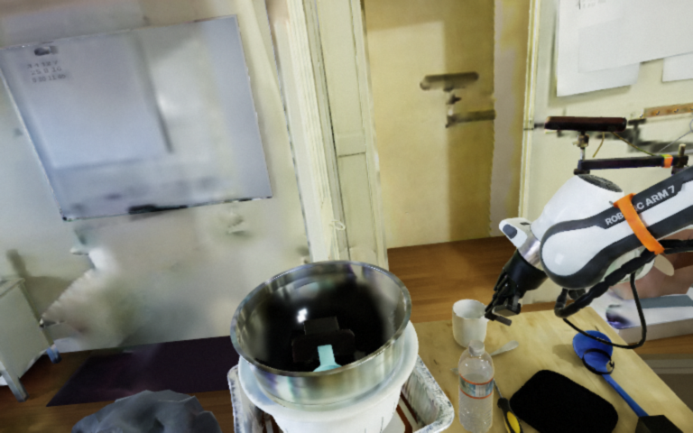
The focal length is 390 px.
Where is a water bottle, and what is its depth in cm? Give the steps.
Location: (481, 381)
Endpoints: (458, 390), (493, 390)
Apparent size = 493 - 458 = 35 px
Actual size ≈ 6.4 cm
Depth = focal length × actual size / apparent size = 390 × 6.4 / 35 = 71.3 cm
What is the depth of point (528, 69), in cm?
195.2
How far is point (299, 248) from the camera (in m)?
2.348
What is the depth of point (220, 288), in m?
2.453
